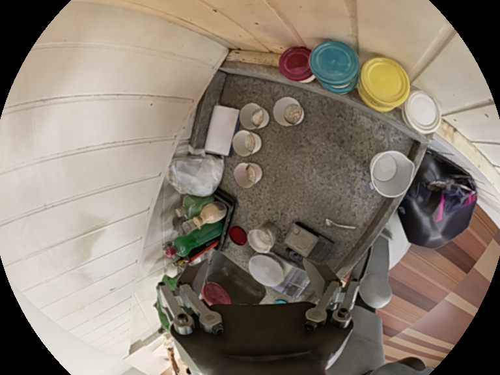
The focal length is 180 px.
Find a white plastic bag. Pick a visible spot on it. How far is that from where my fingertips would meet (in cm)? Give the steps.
Where the fingertips would meet: at (256, 258), depth ~ 18.0 cm
White plastic bag: at (205, 182), depth ~ 57.9 cm
Ahead = object depth - fingertip depth = 57.9 - 18.0 = 39.9 cm
Right of the fingertips ~ -15.5 cm
Down from the fingertips ~ -9.1 cm
Total distance = sqrt(ahead**2 + right**2 + down**2) = sqrt(39.9**2 + (-15.5)**2 + (-9.1)**2) = 43.8 cm
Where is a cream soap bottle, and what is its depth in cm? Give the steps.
Pixel: (212, 209)
Opposite edges: (208, 204), (219, 220)
Apparent size = sqrt((219 - 208)**2 + (220 - 204)**2) = 19 px
True size ~ 6.5 cm
Depth = focal length * true size / apparent size = 180 * 6.5 / 19 = 61.6 cm
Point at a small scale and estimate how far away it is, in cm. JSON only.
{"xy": [299, 241], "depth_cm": 49.2}
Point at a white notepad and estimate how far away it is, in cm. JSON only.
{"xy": [215, 139], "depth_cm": 56.6}
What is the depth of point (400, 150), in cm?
31.6
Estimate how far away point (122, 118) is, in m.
0.288
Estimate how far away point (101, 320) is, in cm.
40.3
